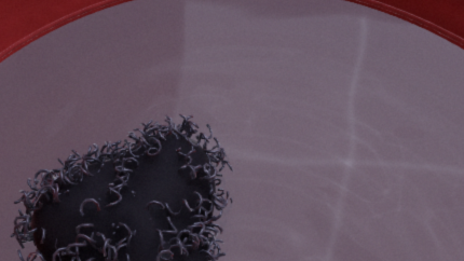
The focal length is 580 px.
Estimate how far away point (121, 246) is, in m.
0.172
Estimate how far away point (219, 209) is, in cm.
19.5
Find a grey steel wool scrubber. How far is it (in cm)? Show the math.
Position in the image: (79, 230)
Opposite edges: (15, 200), (228, 200)
Size in pixels = 228 - 15 = 213 px
True size ≈ 6.9 cm
Depth = focal length * true size / size in pixels = 580 * 6.9 / 213 = 18.8 cm
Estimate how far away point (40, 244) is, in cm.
17.8
